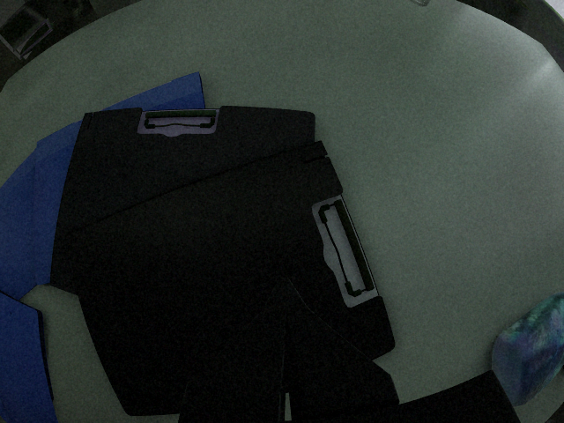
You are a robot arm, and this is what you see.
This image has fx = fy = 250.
Q: how far are the fingertips from point (359, 278) (centimetres)? A rough figure will do.
Answer: I estimate 14 centimetres.
Q: how far are the fingertips from point (415, 176) (centimetres)? A rough figure will do.
Answer: I estimate 23 centimetres.
Q: how far are the fingertips from point (70, 125) (centimetres)? A rough figure will do.
Answer: I estimate 40 centimetres.
